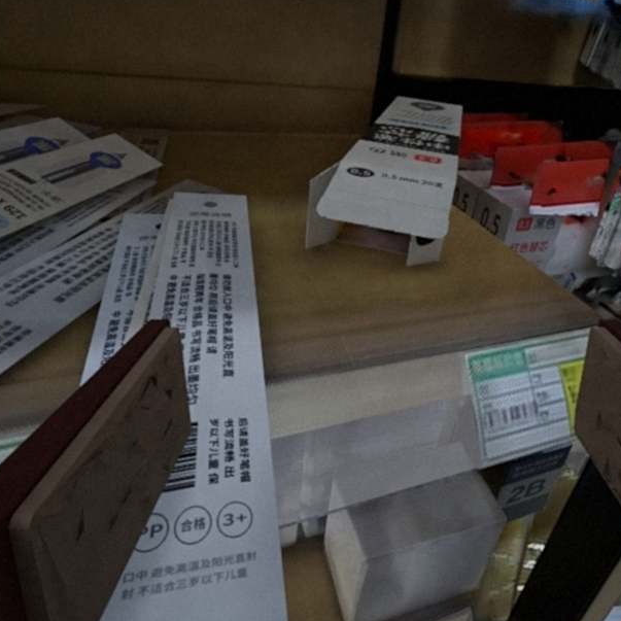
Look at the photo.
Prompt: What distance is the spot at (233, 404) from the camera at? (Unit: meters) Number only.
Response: 0.134

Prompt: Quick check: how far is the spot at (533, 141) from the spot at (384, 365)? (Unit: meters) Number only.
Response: 0.316

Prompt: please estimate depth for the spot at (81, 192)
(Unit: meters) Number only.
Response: 0.234

